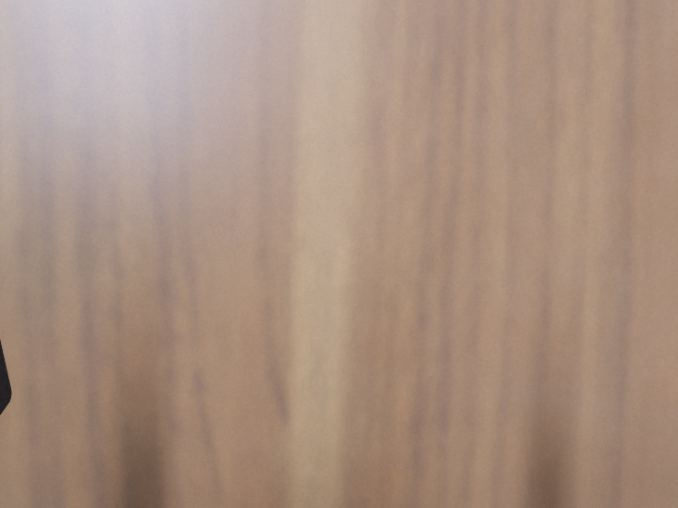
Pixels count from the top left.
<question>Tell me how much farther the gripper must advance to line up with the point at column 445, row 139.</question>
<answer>3.7 inches</answer>
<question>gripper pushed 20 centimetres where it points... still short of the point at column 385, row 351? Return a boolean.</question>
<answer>false</answer>
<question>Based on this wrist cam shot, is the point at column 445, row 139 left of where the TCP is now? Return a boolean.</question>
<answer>false</answer>
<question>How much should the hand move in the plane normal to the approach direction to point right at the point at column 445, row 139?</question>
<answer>0.5 inches right, then 0.5 inches down</answer>
